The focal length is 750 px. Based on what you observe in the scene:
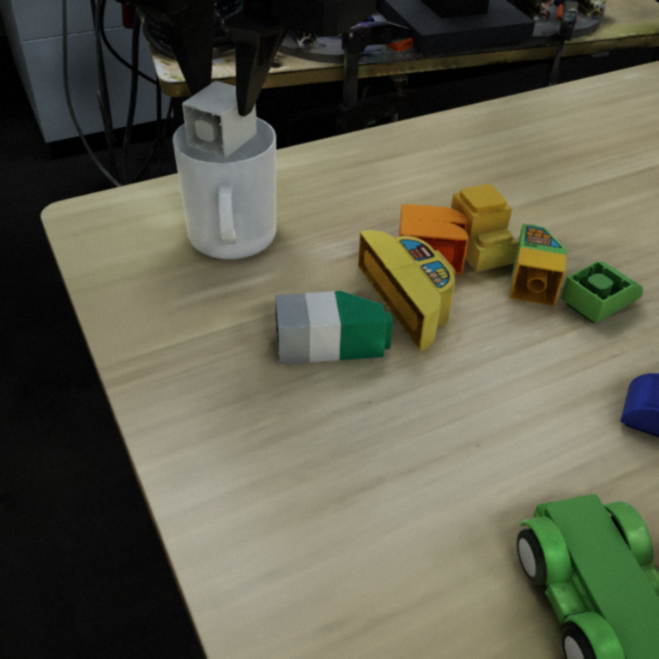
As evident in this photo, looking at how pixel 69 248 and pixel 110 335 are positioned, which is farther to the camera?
pixel 69 248

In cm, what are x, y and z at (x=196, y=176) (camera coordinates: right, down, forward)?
(-8.9, -10.3, 50.9)

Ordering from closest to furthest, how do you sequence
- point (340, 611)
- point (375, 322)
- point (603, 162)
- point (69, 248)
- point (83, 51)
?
point (340, 611) < point (375, 322) < point (69, 248) < point (603, 162) < point (83, 51)

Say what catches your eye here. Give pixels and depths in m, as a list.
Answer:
- green block (595, 299): 0.500 m
- long yellow block (406, 258): 0.511 m
- white toy block (213, 116): 0.499 m

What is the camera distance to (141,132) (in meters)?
2.29

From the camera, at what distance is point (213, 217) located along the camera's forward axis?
52.9 centimetres

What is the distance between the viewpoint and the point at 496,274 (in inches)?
21.76

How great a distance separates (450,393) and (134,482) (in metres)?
1.08

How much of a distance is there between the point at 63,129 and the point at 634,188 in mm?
1871

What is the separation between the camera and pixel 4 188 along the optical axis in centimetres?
210.1

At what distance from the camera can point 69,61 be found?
203.2 centimetres

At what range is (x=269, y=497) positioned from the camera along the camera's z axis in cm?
40.9

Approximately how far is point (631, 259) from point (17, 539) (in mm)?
1161

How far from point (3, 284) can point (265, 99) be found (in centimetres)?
116.2

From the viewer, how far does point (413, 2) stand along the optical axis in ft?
2.91

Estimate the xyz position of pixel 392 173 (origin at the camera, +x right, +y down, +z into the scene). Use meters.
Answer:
(0.054, -0.134, 0.650)

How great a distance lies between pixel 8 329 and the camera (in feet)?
5.57

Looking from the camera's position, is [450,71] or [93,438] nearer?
[450,71]
